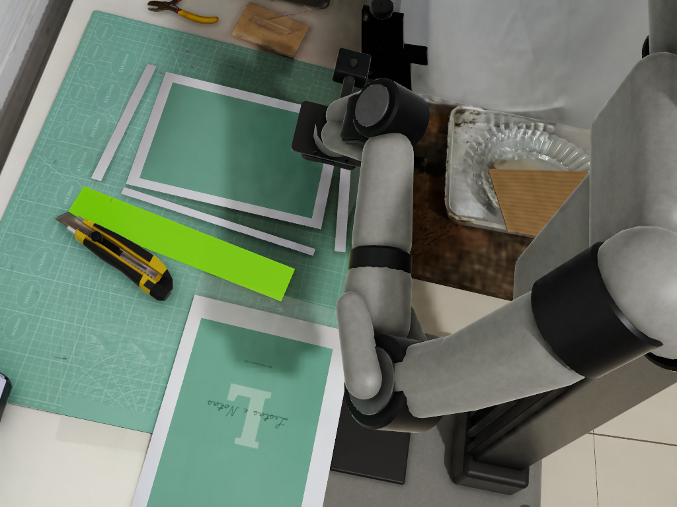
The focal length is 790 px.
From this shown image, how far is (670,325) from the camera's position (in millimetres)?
546

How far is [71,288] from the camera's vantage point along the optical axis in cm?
98.3

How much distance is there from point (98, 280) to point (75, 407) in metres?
0.163

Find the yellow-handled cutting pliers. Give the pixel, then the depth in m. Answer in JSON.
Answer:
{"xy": [198, 19], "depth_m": 1.204}

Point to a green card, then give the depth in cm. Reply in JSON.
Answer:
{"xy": [178, 146], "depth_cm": 110.0}

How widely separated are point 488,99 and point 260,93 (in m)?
0.872

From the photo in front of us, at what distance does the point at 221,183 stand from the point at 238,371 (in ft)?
0.886

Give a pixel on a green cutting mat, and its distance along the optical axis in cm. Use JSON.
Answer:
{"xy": [84, 356], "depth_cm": 94.7}

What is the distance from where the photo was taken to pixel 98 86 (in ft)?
3.695

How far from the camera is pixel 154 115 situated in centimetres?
111.6

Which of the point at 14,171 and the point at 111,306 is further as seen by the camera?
the point at 14,171

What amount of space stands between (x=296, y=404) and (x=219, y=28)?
1.970 ft

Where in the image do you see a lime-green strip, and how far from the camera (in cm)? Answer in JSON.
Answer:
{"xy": [157, 236], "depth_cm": 103.1}

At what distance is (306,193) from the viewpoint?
1.100 meters

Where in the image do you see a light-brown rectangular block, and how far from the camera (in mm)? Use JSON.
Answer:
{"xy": [289, 30], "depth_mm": 1226}

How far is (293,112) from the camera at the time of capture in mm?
1160

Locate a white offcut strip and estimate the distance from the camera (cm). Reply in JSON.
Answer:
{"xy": [272, 237], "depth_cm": 105.9}

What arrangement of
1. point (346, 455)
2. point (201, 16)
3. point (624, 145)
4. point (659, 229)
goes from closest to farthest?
point (659, 229)
point (624, 145)
point (201, 16)
point (346, 455)

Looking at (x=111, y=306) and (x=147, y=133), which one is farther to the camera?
(x=147, y=133)

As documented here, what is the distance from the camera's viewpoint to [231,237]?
41.42 inches

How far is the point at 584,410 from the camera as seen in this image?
1157 millimetres

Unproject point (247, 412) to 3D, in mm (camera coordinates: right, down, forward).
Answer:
(-109, 190, 947)

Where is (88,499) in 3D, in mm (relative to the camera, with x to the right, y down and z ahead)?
(-276, 273, 877)
